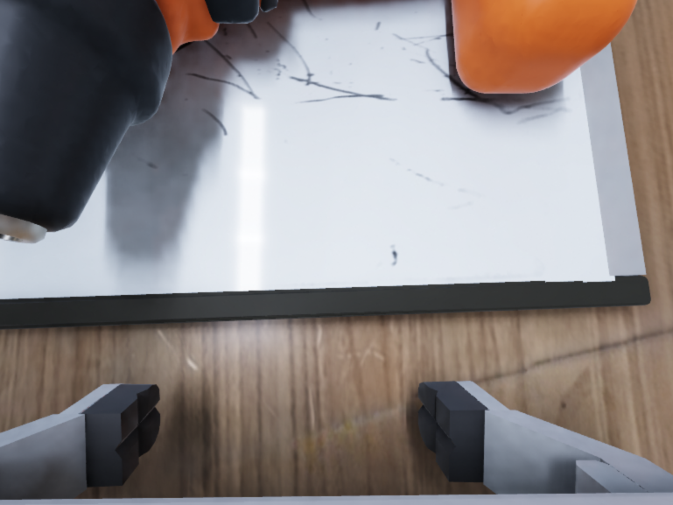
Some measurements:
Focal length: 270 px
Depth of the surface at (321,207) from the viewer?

107 millimetres

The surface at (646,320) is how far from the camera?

134 millimetres

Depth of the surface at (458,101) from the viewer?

121 millimetres

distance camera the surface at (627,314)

133 millimetres

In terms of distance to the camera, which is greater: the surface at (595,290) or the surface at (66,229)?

The surface at (595,290)

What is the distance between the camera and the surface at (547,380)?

124 millimetres

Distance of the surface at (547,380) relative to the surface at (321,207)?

117 millimetres

